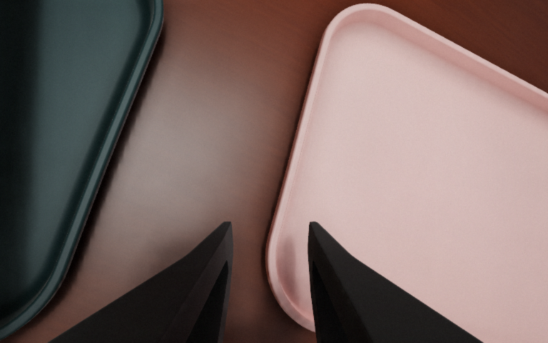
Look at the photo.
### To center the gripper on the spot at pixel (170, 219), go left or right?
For the spot at pixel (170, 219), it's left.

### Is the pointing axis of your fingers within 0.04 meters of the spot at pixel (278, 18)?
No

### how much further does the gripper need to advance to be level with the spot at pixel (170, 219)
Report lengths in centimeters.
It's 1.7 centimeters.

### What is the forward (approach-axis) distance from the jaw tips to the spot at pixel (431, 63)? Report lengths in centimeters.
Something like 10.6 centimeters.

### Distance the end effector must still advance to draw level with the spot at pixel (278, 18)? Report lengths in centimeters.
Still 9.3 centimeters.

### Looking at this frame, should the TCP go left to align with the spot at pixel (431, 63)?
No

